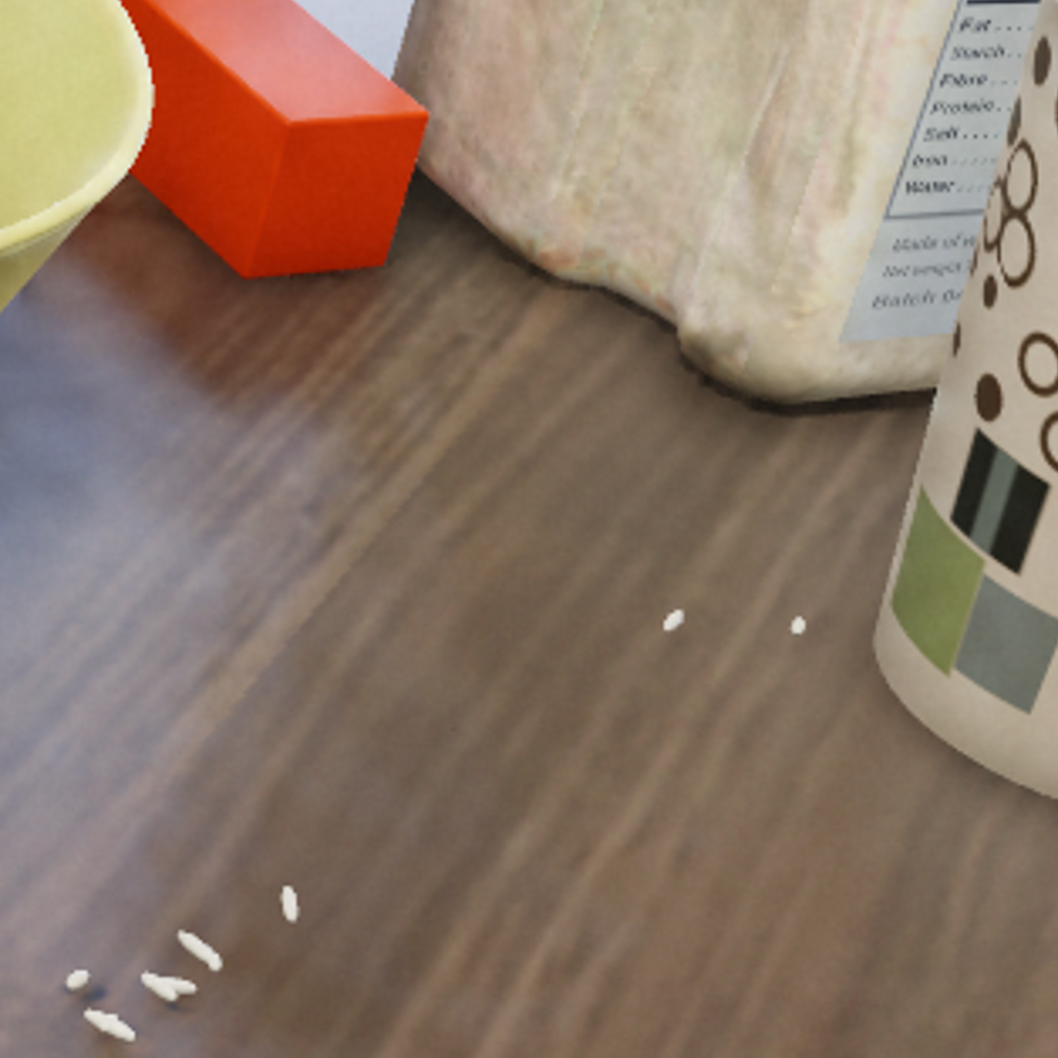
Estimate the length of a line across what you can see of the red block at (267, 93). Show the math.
Real size ~ 4.1 cm
Endpoints: (171, 208), (323, 27)
Size in the image = sqrt((323 - 171)**2 + (208 - 27)**2) = 236 px
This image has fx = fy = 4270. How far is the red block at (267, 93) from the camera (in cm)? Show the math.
Depth = focal length * real size / size in the image = 4270 * 4.1 / 236 = 74.2 cm
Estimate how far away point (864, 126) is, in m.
0.683
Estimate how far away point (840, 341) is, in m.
0.702
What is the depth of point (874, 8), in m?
0.675
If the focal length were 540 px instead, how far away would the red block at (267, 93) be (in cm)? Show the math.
Depth = focal length * real size / size in the image = 540 * 4.1 / 236 = 9.4 cm
